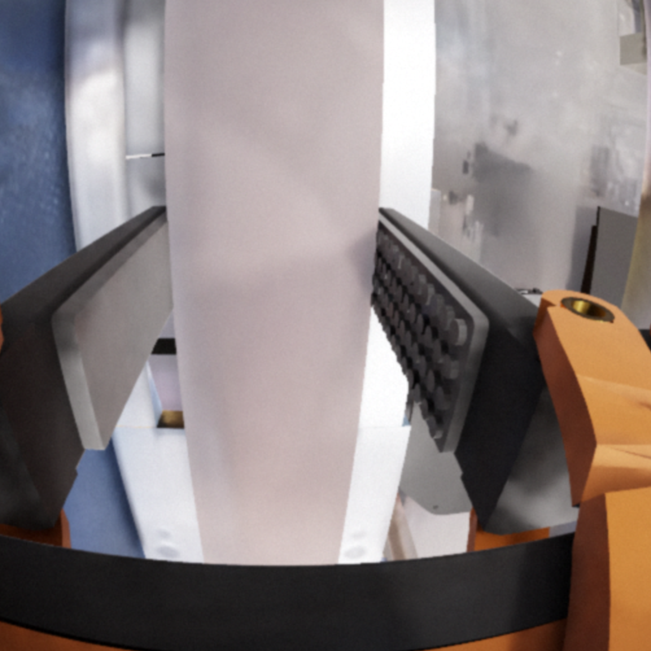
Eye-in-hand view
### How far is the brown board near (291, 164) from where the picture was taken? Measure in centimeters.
roughly 8.7 cm

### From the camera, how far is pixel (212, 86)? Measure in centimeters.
roughly 7.9 cm

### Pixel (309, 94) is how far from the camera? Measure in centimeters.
roughly 8.2 cm

